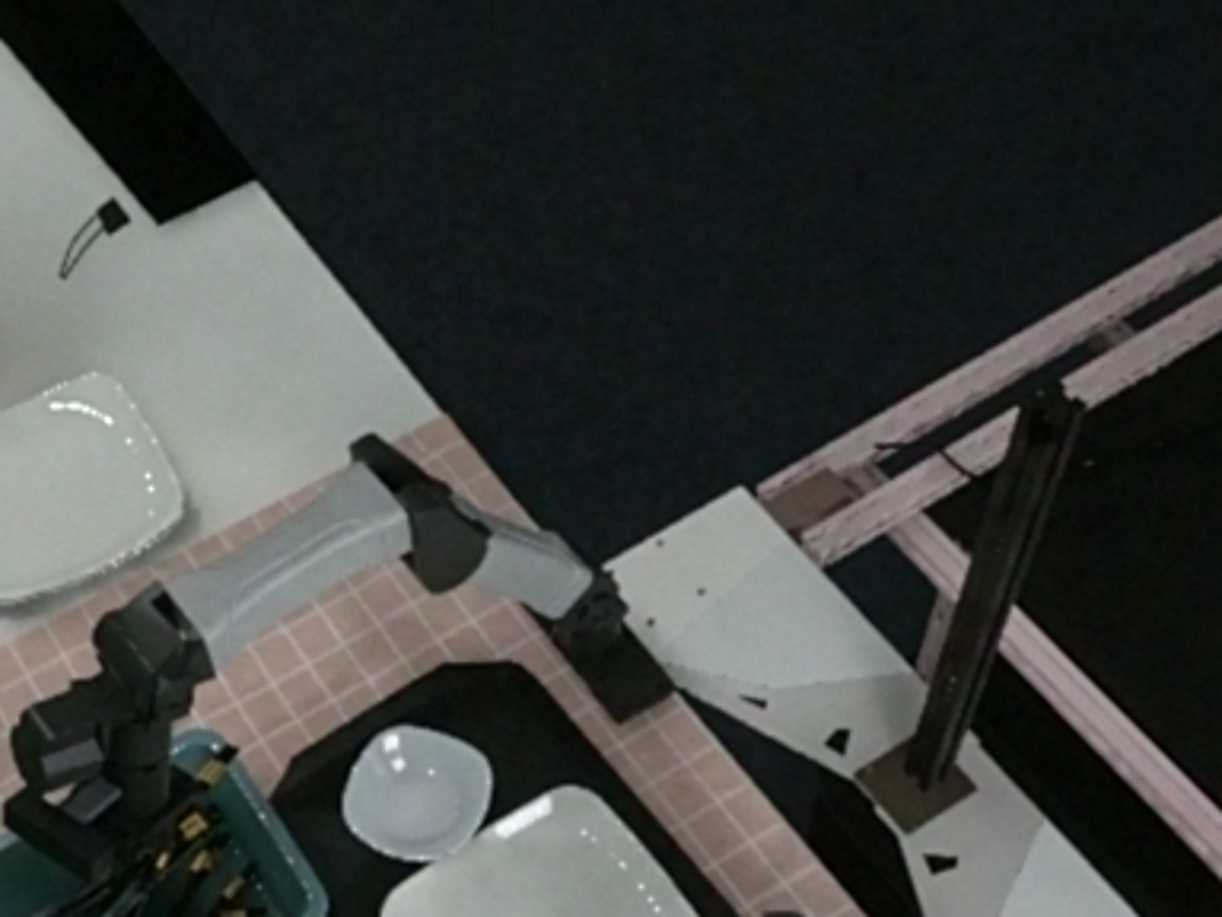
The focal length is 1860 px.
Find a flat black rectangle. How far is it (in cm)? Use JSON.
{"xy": [52, 4], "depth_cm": 236.3}
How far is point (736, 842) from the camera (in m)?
1.67
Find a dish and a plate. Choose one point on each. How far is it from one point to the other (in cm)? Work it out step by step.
Dish: pixel (440, 813), depth: about 169.9 cm
Plate: pixel (77, 498), depth: about 192.6 cm
Gap across the image: about 47.2 cm
Depth gap = 192.6 - 169.9 = 22.7 cm
Total distance = sqrt(gap across the image^2 + depth gap^2) = sqrt(47.2^2 + 22.7^2) = 52.4 cm
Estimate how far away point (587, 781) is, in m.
1.71
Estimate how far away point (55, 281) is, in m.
2.12
